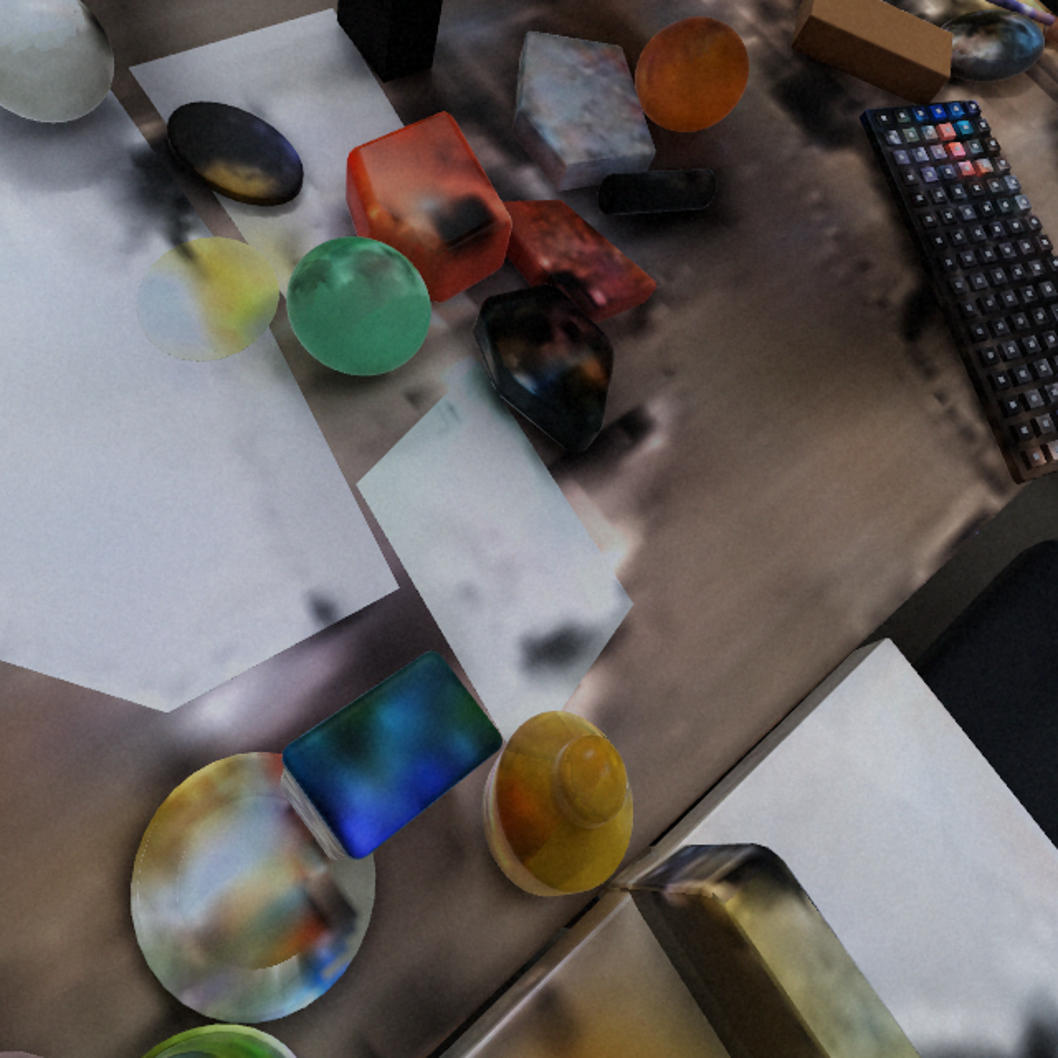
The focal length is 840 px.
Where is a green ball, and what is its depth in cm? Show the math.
Pixel: (366, 331)
Opposite edges: (286, 305), (431, 305)
Size in the image = 431 - 286 = 145 px
Real size ~ 7.1 cm
Distance from the camera = focal length * real size / size in the image = 840 * 7.1 / 145 = 41.1 cm
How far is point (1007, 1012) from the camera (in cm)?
39.3
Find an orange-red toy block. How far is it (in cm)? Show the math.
Pixel: (422, 197)
Opposite edges: (382, 135), (469, 287)
Size in the image = sqrt((469 - 382)**2 + (287 - 135)**2) = 175 px
Real size ~ 9.5 cm
Distance from the camera = focal length * real size / size in the image = 840 * 9.5 / 175 = 45.6 cm
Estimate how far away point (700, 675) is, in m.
0.442
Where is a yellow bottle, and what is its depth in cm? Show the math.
Pixel: (564, 804)
Opposite edges: (557, 710), (557, 895)
Size in the image = 895 - 710 = 185 px
Real size ~ 7.2 cm
Distance from the camera = focal length * real size / size in the image = 840 * 7.2 / 185 = 32.7 cm
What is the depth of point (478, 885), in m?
0.378
